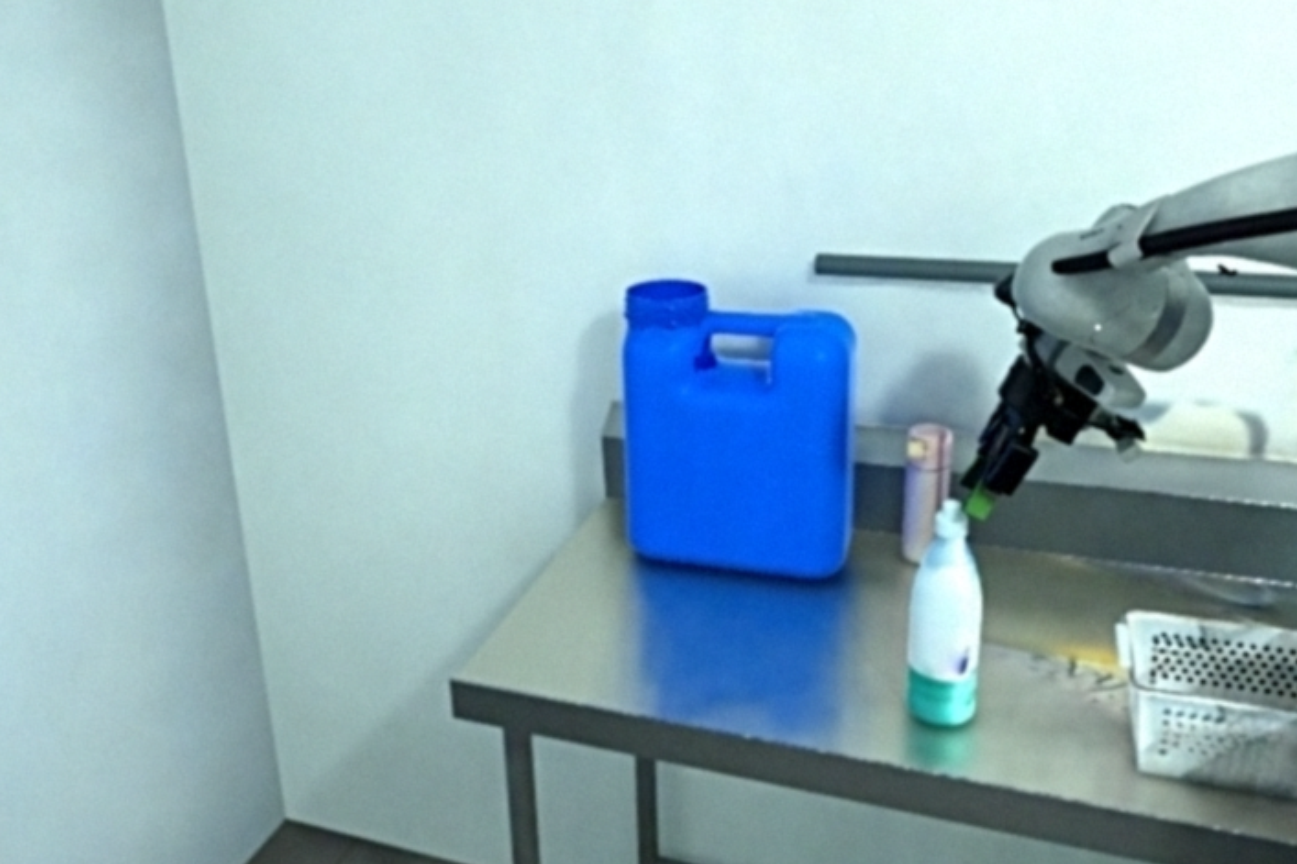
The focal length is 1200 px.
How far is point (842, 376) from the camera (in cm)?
160.6
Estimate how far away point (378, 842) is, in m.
2.540
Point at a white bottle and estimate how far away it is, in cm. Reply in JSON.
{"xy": [949, 633], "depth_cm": 133.4}
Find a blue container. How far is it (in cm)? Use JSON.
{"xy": [749, 433], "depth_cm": 165.3}
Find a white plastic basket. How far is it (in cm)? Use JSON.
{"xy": [1198, 699], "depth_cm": 122.2}
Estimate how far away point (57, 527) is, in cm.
194.0
